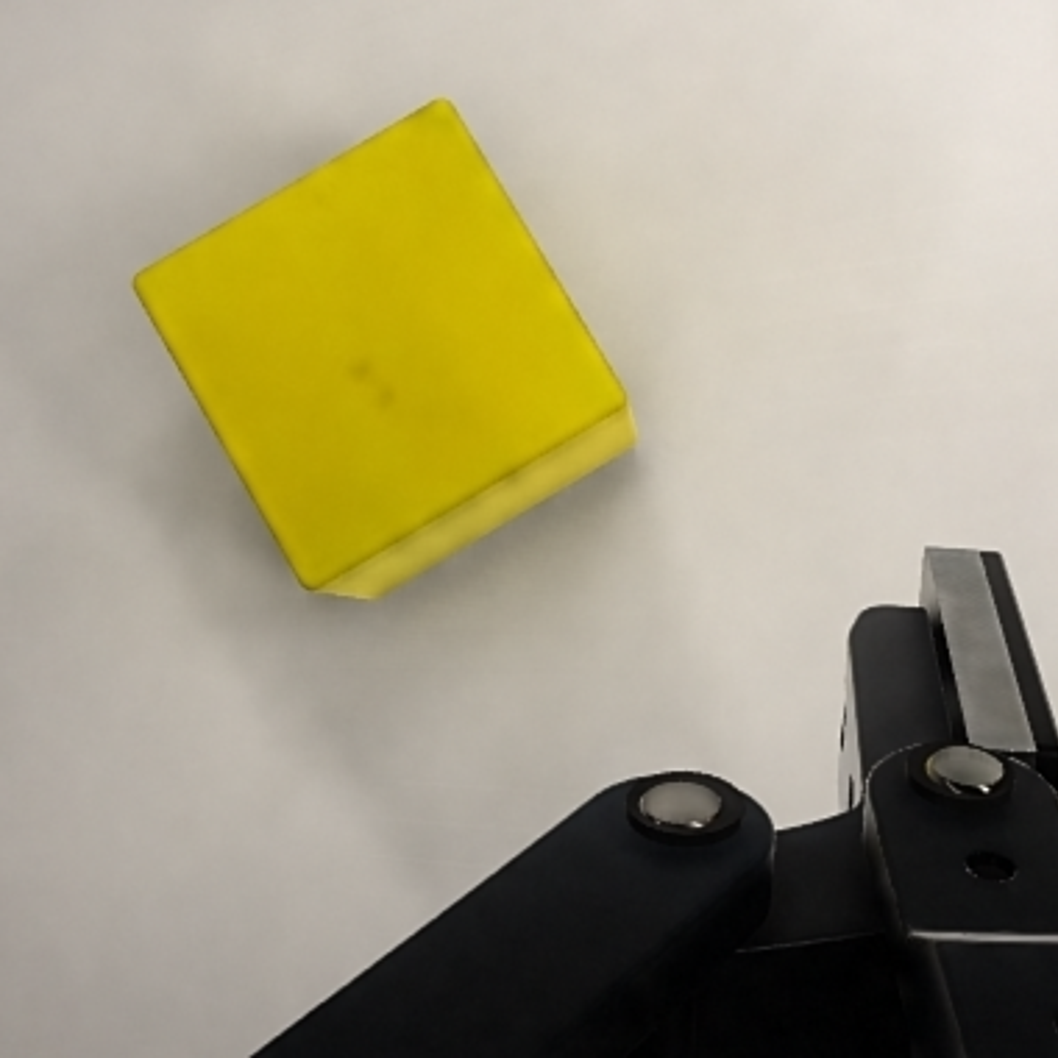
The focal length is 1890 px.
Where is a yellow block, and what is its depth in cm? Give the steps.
Pixel: (324, 371)
Edges: (227, 453), (548, 262)
Apparent span = sqrt((548 - 227)^2 + (453 - 262)^2) = 374 px
True span: about 4.9 cm
Distance from the camera = focal length * true span / apparent span = 1890 * 4.9 / 374 = 24.8 cm
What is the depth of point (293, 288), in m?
0.25
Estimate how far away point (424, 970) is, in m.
0.10
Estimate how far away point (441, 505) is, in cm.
24.5
